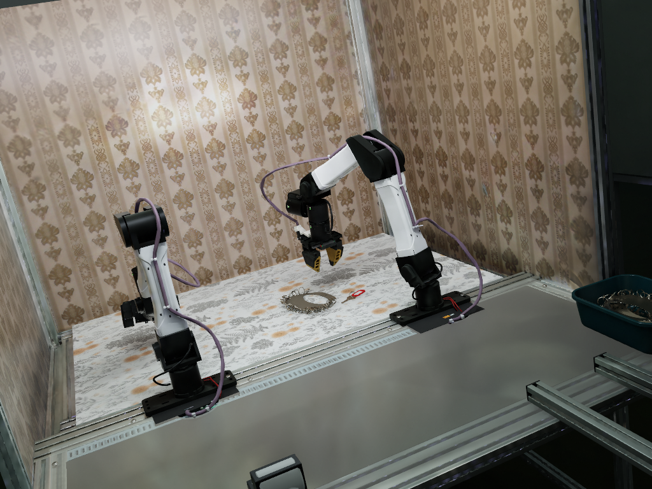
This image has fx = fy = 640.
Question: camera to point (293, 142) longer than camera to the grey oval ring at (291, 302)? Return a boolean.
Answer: true

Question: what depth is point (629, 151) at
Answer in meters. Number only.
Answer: 2.61

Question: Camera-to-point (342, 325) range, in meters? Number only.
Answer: 1.60

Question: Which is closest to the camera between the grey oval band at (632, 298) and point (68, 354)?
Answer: grey oval band at (632, 298)

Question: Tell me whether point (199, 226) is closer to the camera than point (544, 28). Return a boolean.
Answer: false

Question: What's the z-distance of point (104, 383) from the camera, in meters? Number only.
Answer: 1.53

